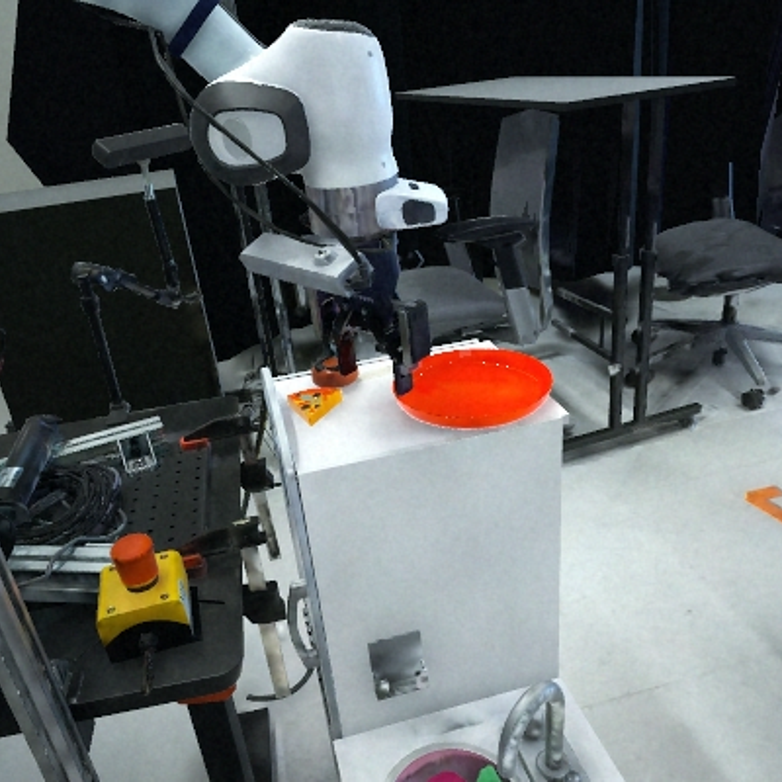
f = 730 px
[request] How much jaw opening does the yellow emergency stop box at (145, 607) require (cm)?
[reply] Roughly 8.3 cm.
[request] How distant is the orange pizza slice toy at (305, 401) from the yellow emergency stop box at (145, 607) (cm)?
[reply] Roughly 29.3 cm.
[request] please estimate depth for the orange pizza slice toy at (305, 401)
Measure in cm.
[reply] Roughly 84.8 cm.
